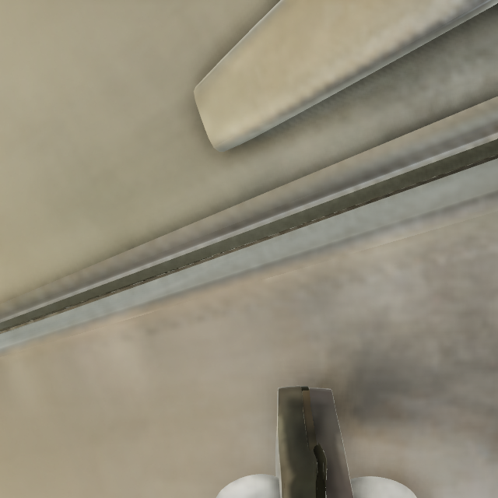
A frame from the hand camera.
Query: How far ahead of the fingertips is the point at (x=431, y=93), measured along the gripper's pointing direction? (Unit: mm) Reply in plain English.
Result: The along-axis distance from the fingertips to the point at (x=431, y=93) works out to 54 millimeters.
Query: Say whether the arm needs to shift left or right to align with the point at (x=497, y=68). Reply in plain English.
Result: From the hand's current position, the point at (x=497, y=68) is to the right.
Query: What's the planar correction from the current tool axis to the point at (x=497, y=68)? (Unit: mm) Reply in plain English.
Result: To line the gripper up with the point at (x=497, y=68) in its own frame, it should move 49 millimeters right and 70 millimeters up.
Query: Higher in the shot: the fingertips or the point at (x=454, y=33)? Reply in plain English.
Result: In the shot, the point at (x=454, y=33) appears higher than the fingertips.
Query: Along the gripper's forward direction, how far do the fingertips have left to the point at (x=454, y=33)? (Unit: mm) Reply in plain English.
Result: The gripper's remaining advance to be level with the point at (x=454, y=33) is 54 millimeters.
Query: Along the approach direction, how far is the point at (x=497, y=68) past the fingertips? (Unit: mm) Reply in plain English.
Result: Along the gripper's pointing direction, the point at (x=497, y=68) lies ahead of the fingertips by 46 millimeters.
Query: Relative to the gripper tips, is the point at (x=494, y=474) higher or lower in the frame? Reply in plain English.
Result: The point at (x=494, y=474) is lower in the frame.
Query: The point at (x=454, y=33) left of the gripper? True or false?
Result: False
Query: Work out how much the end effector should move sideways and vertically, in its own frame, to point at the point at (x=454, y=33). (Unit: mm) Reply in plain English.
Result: To center the point at (x=454, y=33) on the tool axis, the gripper moves 40 millimeters right and 78 millimeters up.
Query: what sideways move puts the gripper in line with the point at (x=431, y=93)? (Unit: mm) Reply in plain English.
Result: The left/right displacement of the point at (x=431, y=93) relative to the tool tip is 37 millimeters right.
